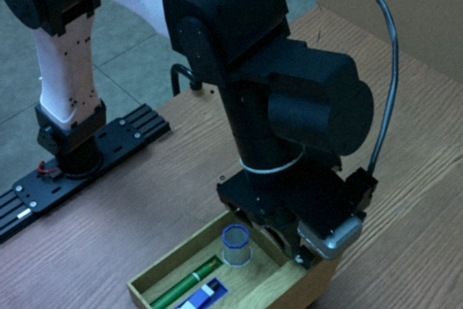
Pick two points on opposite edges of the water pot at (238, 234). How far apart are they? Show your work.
True span ≈ 3.4 cm
Opposite edges: (223, 245), (248, 245)
Apparent span = 248 - 223 = 25 px
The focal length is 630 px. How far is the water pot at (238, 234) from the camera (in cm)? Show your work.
Depth = focal length * true span / apparent span = 630 * 3.4 / 25 = 85.7 cm
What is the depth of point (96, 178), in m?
0.947
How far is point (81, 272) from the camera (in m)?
0.865
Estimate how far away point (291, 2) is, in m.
2.414
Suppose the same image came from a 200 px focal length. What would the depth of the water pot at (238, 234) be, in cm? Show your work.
Depth = focal length * true span / apparent span = 200 * 3.4 / 25 = 27.2 cm
